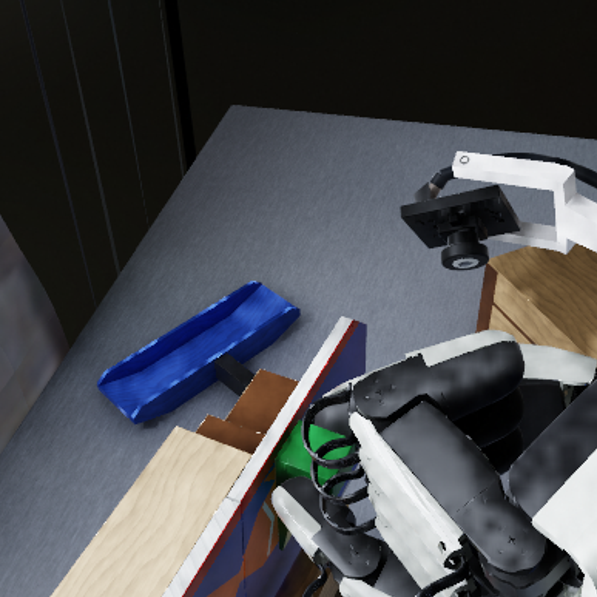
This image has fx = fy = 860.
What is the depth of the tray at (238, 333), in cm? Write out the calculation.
Real size ≈ 14.5 cm
Edge pixels: (123, 413), (296, 306)
Apparent size = √((296 − 123)² + (413 − 306)²) = 203 px
Distance from the camera = focal length × real size / apparent size = 860 × 14.5 / 203 = 61.4 cm
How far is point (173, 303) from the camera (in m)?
0.66
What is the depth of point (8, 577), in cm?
49.2
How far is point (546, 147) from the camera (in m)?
0.78
